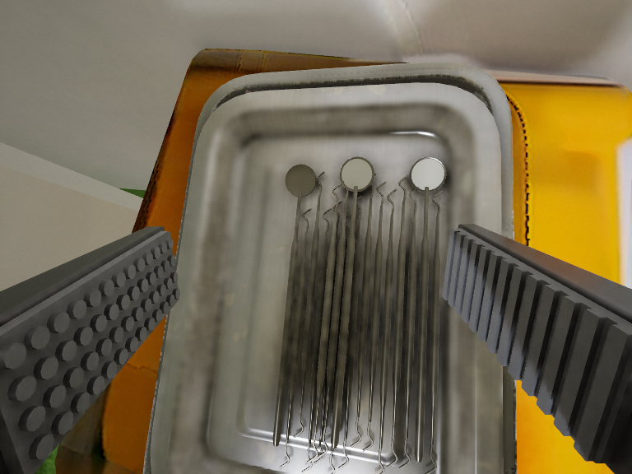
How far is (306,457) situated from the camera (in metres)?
0.181

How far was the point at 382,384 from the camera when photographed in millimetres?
174

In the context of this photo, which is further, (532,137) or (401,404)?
(532,137)

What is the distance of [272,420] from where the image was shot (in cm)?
18.7

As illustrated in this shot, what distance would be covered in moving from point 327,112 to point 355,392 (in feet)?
0.558

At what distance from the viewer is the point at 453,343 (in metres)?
0.171

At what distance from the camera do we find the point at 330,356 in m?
0.177

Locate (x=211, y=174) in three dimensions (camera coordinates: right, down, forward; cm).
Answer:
(-6.8, -4.1, 20.5)

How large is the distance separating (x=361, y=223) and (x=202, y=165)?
0.110 m

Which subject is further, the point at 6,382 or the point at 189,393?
the point at 189,393

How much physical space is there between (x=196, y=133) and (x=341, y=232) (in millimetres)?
127

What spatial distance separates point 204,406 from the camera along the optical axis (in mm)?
197

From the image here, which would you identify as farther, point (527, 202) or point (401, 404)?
point (527, 202)

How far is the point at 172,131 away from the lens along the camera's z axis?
0.256m

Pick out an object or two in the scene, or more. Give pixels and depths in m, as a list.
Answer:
- probe (409, 373): 0.172 m
- dental mirror (300, 187): 0.206 m

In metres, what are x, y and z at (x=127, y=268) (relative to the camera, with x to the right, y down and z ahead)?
(-0.040, 0.007, 0.067)

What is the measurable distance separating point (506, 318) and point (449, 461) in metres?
0.143

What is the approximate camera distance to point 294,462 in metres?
0.182
